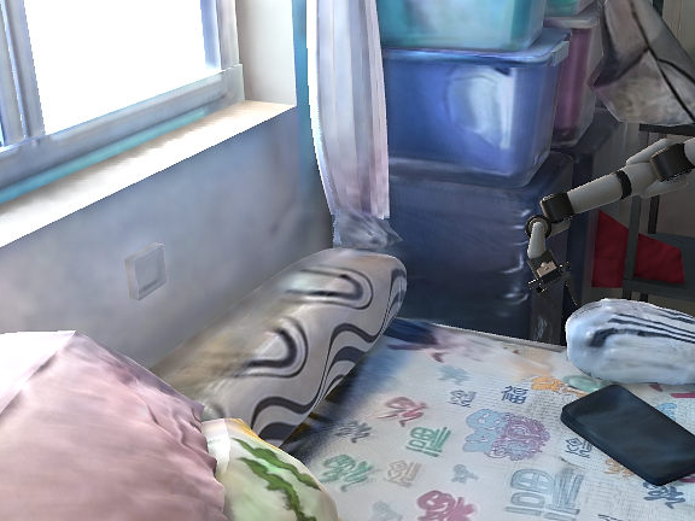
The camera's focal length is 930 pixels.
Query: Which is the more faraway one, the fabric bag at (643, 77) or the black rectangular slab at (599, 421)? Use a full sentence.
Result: Between the fabric bag at (643, 77) and the black rectangular slab at (599, 421), the greater distance from the camera belongs to the fabric bag.
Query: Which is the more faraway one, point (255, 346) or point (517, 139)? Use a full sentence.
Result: Between point (255, 346) and point (517, 139), the greater distance from the camera belongs to point (517, 139).
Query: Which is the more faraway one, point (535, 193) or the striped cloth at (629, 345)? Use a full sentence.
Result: Between point (535, 193) and the striped cloth at (629, 345), the greater distance from the camera belongs to point (535, 193).
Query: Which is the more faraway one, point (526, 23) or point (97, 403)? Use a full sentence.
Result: Between point (526, 23) and point (97, 403), the greater distance from the camera belongs to point (526, 23).
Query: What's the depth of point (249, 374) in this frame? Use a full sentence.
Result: Measured from the camera, point (249, 374) is 1.7 meters away.
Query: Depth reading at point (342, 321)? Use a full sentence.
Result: From where the picture was taken, point (342, 321) is about 2.0 meters away.
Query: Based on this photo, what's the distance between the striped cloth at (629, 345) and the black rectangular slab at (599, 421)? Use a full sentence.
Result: As the crow flies, the striped cloth at (629, 345) to the black rectangular slab at (599, 421) is 0.2 meters.
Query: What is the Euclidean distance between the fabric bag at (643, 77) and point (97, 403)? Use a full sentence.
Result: The distance separating the fabric bag at (643, 77) and point (97, 403) is roughly 1.7 meters.
